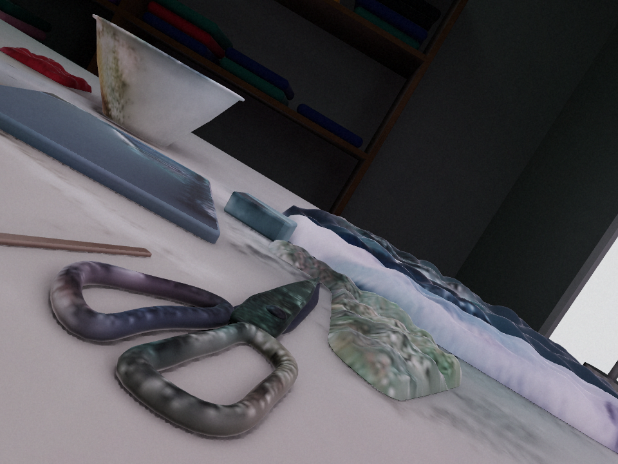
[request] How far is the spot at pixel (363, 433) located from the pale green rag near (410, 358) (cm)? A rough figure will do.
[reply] roughly 11 centimeters
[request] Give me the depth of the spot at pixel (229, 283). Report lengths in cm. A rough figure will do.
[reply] roughly 30 centimeters
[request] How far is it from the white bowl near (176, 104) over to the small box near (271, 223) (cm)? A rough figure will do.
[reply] roughly 24 centimeters
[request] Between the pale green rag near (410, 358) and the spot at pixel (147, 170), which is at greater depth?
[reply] the spot at pixel (147, 170)
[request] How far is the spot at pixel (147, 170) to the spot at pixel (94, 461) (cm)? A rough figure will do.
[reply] roughly 33 centimeters
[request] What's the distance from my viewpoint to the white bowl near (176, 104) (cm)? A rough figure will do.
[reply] roughly 63 centimeters
